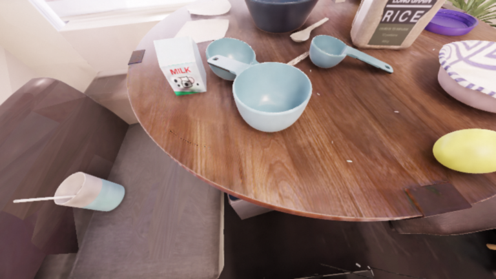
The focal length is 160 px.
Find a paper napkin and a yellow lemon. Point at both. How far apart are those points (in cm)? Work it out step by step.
Paper napkin: at (220, 8), depth ≈ 44.4 cm
Yellow lemon: at (458, 143), depth ≈ 15.5 cm
Offset across the image ≈ 46.5 cm
Depth offset = 44.4 - 15.5 = 28.9 cm
Straight-line distance = sqrt(offset across the image^2 + depth offset^2) = sqrt(46.5^2 + 28.9^2) = 54.7 cm
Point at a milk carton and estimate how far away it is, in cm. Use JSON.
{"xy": [172, 59], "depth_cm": 22.1}
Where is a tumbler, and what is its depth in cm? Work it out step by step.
Location: (95, 188)
Edges: (68, 206), (71, 175)
Span in the image = sqrt((71 - 68)^2 + (206 - 175)^2) = 31 px
True span ≈ 14.4 cm
Distance from the camera = focal length * true span / span in the image = 160 * 14.4 / 31 = 74.3 cm
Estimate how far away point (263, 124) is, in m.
0.180
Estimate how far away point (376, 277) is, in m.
0.923
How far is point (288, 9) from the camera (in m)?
0.301
